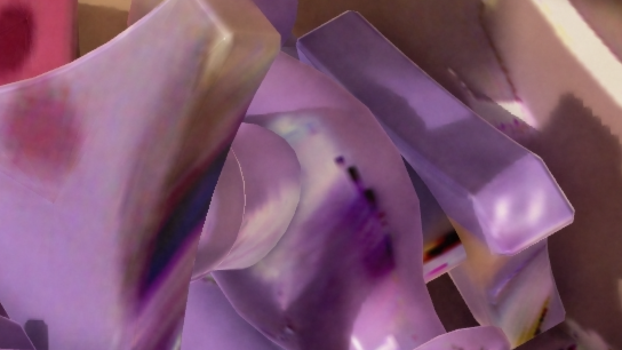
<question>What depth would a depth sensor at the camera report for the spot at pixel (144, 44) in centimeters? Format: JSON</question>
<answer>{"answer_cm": 19.7}</answer>
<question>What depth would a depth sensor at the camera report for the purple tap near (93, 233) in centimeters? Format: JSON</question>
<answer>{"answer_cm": 20.1}</answer>
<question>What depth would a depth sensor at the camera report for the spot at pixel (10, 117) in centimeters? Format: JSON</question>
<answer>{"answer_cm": 20.7}</answer>
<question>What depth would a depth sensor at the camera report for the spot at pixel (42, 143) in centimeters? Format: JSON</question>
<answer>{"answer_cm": 20.5}</answer>
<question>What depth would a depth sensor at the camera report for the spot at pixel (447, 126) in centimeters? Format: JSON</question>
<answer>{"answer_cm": 25.0}</answer>
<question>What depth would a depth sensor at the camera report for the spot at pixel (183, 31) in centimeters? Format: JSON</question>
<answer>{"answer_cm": 19.4}</answer>
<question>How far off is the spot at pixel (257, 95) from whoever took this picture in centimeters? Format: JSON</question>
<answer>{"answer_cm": 23.5}</answer>
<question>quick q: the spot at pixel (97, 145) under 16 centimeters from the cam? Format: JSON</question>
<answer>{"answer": false}</answer>
